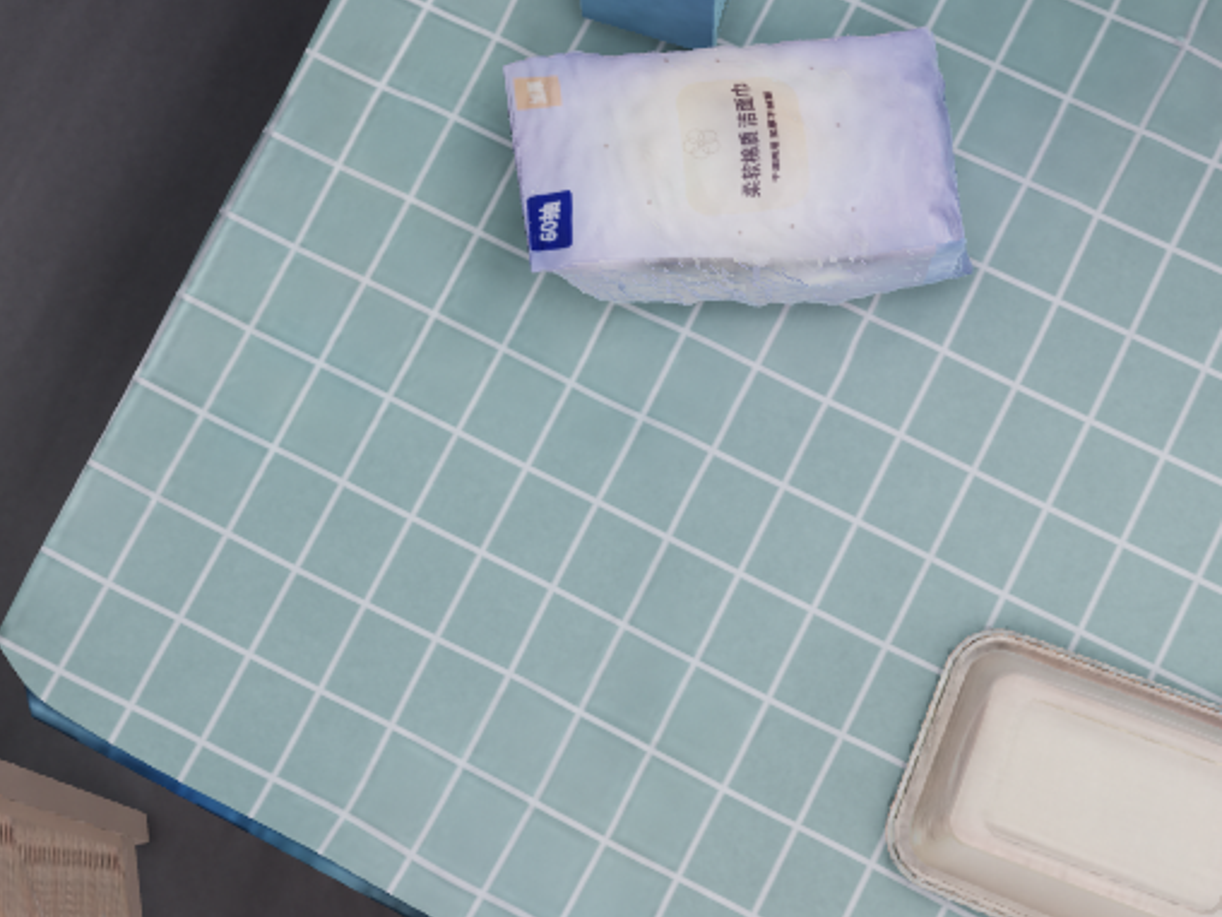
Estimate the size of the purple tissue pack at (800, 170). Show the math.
Physical span ~ 20.1 cm
Edges: (519, 190), (954, 160)
Span in the image = sqrt((954 - 519)**2 + (190 - 160)**2) = 436 px
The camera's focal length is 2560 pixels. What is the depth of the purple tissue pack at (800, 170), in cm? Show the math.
Depth = focal length * physical span / span in the image = 2560 * 20.1 / 436 = 118.0 cm
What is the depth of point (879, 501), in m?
1.24
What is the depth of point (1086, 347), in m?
1.25
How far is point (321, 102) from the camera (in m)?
1.32
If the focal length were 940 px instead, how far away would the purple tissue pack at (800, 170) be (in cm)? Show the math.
Depth = focal length * physical span / span in the image = 940 * 20.1 / 436 = 43.3 cm
